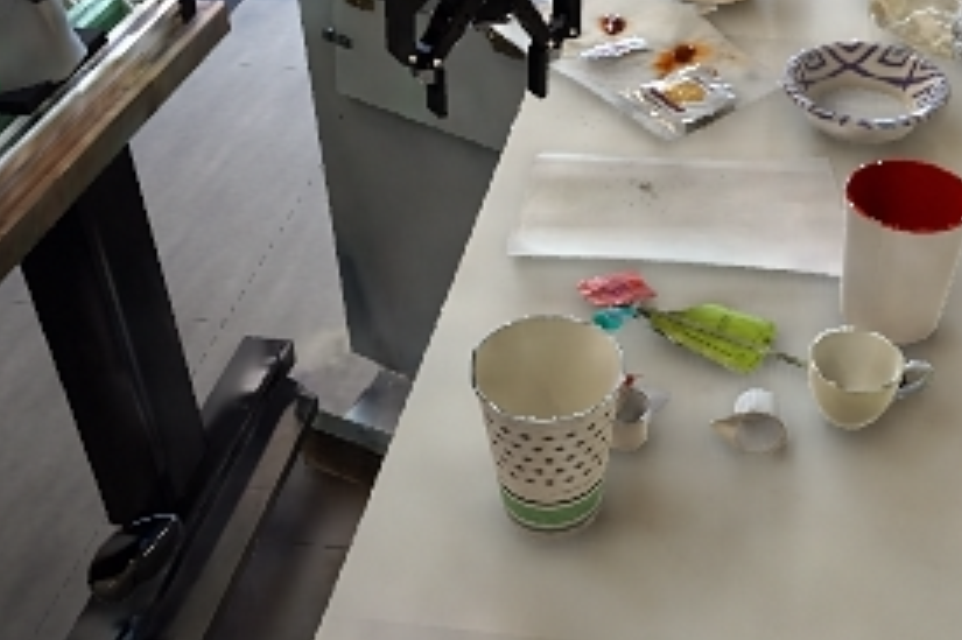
the paper cup @ (x=540, y=407) est. width (millimetres) = 69
the paper cup @ (x=540, y=407) maximum length (millimetres) = 132
the white paper sheet @ (x=687, y=208) vs the paper cup @ (x=540, y=407) farther = white paper sheet
